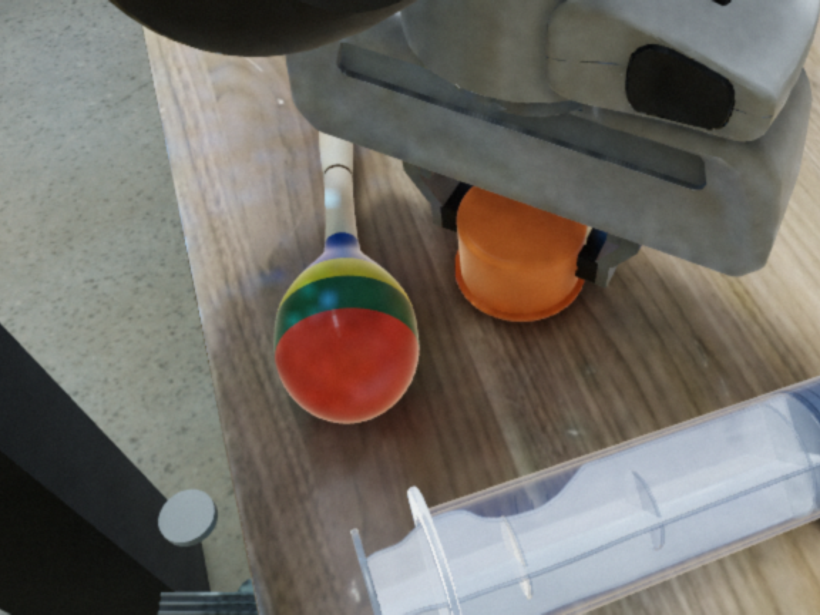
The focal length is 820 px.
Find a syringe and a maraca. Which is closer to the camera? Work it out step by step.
Syringe: pixel (795, 459), depth ~ 27.9 cm
Maraca: pixel (355, 306), depth ~ 30.7 cm
Comparison: 27.9 < 30.7
Answer: syringe
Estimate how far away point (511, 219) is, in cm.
35.0
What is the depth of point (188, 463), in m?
1.27
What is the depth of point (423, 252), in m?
0.39
